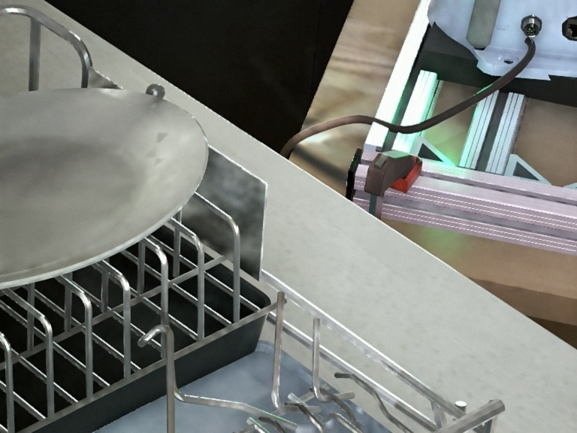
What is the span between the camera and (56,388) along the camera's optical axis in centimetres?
110.4

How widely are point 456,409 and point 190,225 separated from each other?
0.203 meters

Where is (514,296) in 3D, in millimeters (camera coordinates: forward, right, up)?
(1643, 173, -61)

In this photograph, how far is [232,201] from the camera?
46.56 inches

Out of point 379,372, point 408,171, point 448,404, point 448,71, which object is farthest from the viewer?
point 448,71

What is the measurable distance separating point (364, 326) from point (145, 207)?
0.247 meters

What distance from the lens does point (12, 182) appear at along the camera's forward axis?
116.0cm

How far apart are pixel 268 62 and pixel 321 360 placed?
115.6cm

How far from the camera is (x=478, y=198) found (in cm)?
166.8

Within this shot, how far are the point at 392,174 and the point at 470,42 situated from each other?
21.7 centimetres

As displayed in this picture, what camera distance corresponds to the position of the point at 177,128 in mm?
1161

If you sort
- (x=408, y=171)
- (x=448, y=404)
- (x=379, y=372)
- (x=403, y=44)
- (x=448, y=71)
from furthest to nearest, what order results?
(x=403, y=44)
(x=448, y=71)
(x=408, y=171)
(x=379, y=372)
(x=448, y=404)

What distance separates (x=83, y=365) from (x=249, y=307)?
10.4cm

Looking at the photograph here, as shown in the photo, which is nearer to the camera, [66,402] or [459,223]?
[66,402]

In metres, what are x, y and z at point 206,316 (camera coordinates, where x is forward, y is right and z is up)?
(1.216, -0.046, -0.056)

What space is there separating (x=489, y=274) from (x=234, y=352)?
19.58 inches

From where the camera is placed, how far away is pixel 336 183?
1.734 meters

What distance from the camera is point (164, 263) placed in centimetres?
109.4

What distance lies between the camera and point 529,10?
178.0cm

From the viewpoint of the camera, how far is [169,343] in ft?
3.511

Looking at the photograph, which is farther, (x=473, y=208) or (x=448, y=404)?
(x=473, y=208)

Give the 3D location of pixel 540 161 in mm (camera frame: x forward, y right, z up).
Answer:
(1785, 210, 46)

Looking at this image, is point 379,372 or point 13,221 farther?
point 379,372
